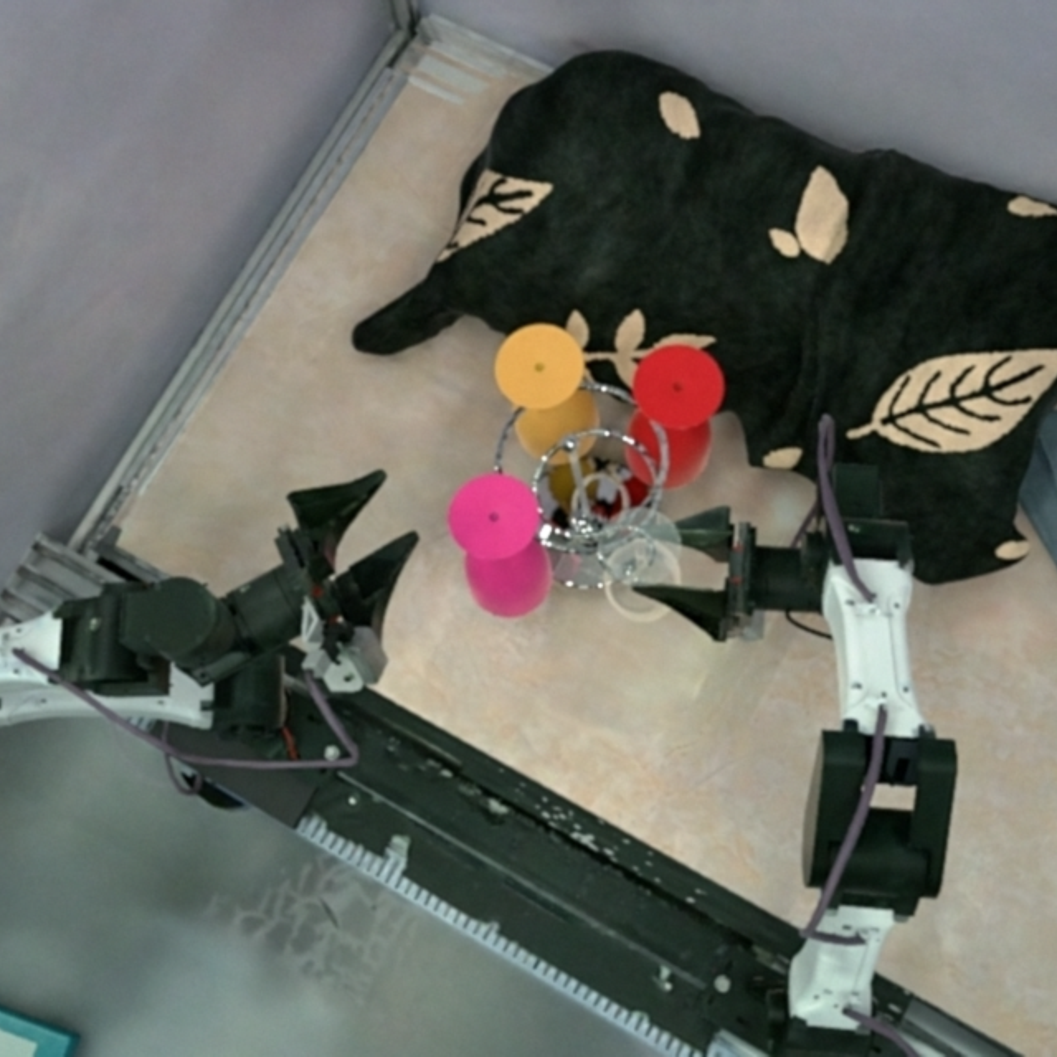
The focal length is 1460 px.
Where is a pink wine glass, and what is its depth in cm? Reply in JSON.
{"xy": [506, 554], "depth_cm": 124.3}
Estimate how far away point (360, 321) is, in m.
1.526
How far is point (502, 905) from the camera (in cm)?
140.8
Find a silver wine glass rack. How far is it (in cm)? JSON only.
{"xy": [590, 484], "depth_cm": 148.5}
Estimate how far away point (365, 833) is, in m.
1.438
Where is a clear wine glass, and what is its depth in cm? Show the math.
Position in the image: (653, 555)
Edge pixels: (604, 564), (678, 564)
Span in the image = 678 − 604 = 74 px
Actual span ≈ 6.2 cm
Distance from the camera = focal length × actual span / span in the image = 1460 × 6.2 / 74 = 122.3 cm
